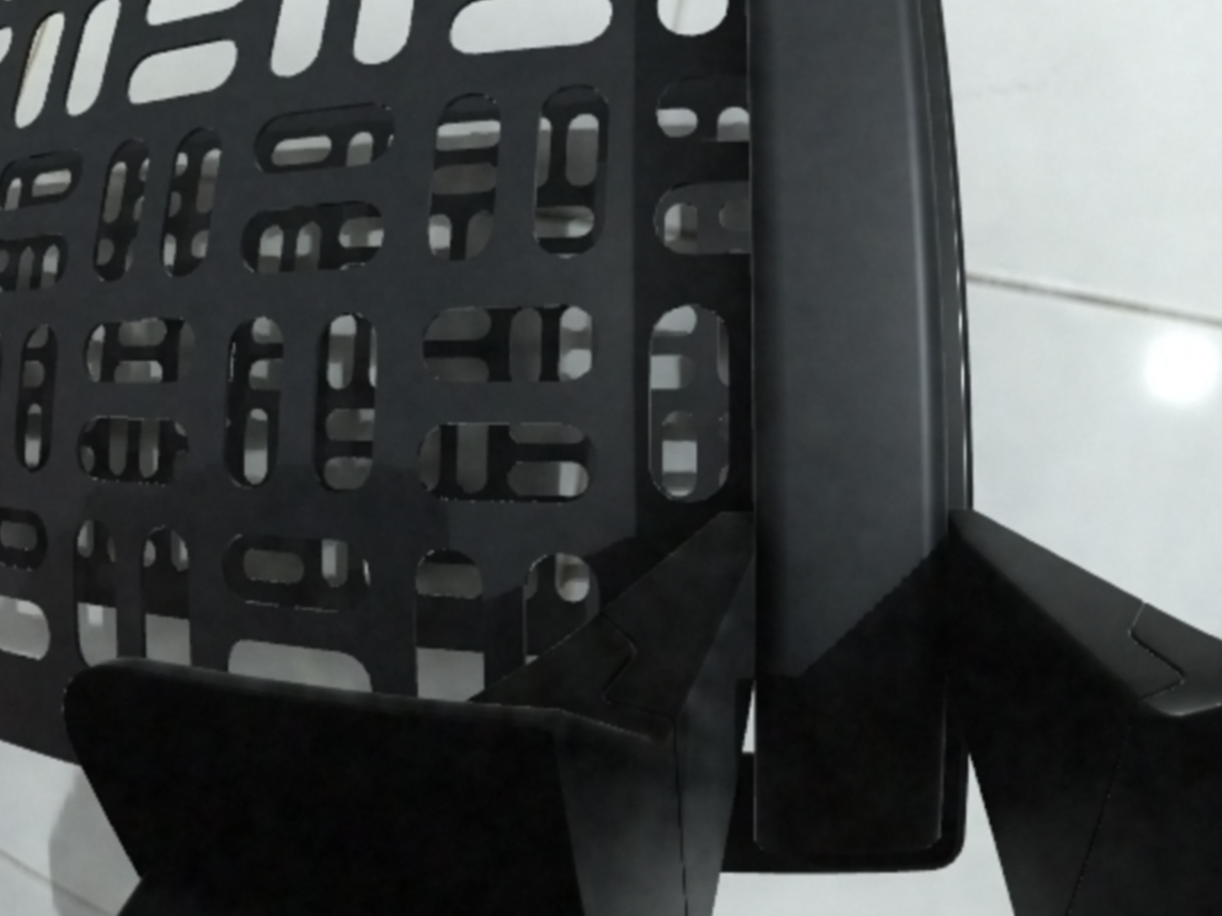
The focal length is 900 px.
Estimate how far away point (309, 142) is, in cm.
39.2
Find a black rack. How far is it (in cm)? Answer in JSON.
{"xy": [412, 293], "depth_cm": 13.8}
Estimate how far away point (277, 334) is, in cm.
37.9
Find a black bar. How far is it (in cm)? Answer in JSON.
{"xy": [882, 302], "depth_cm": 9.9}
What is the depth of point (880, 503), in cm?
9.7
